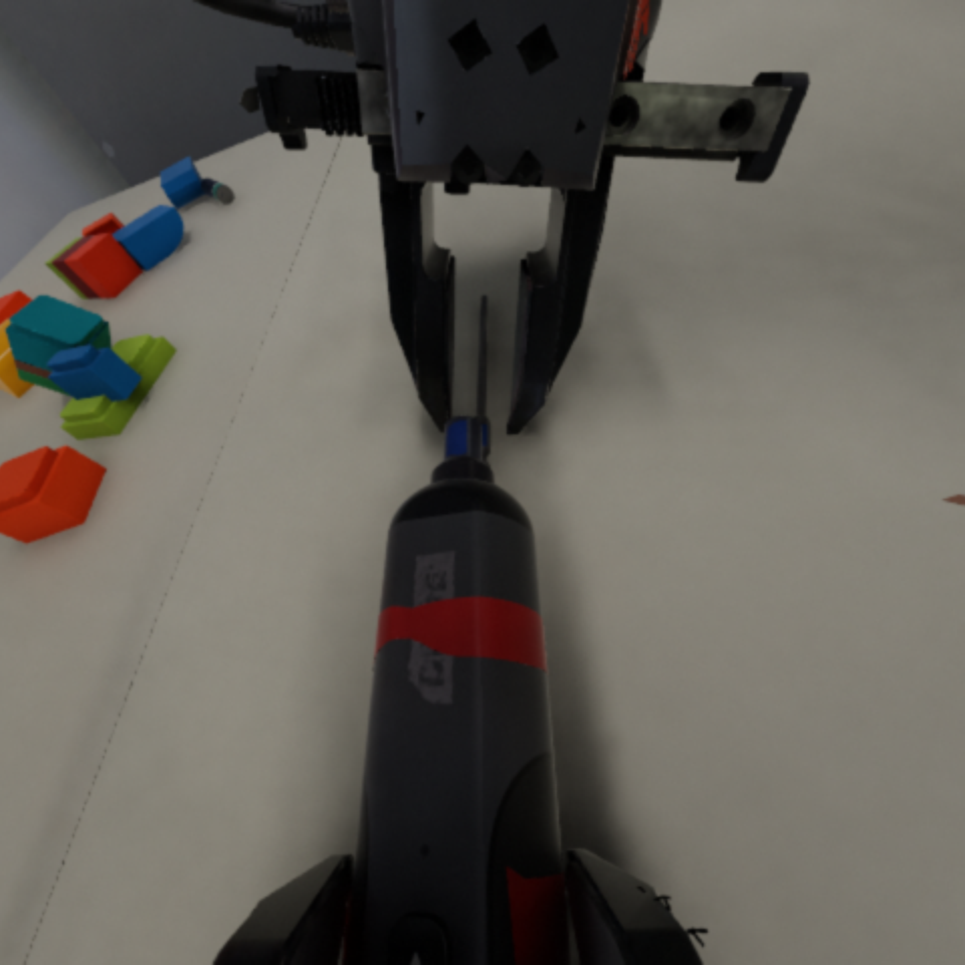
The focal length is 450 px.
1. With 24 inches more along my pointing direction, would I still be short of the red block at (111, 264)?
no
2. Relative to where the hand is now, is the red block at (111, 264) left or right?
To grasp the red block at (111, 264), the jaws have to slide left.
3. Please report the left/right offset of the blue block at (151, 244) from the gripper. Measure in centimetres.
The arm's lateral step to align the jaws with the blue block at (151, 244) is 24.2 centimetres to the left.
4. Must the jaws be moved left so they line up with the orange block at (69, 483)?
yes
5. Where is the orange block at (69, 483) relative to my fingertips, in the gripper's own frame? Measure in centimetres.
The fingertips will meet the orange block at (69, 483) after a gripper-frame move of 17.3 centimetres to the left, 6.4 centimetres up and 12.0 centimetres forward.
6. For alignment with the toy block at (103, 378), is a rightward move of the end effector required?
no
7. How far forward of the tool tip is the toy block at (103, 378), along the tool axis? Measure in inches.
Projected onto the approach axis, the distance from the fingertips to the toy block at (103, 378) comes to 5.6 inches.
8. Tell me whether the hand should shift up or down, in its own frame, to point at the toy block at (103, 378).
In the tool frame, the vertical direction toward the toy block at (103, 378) is up.
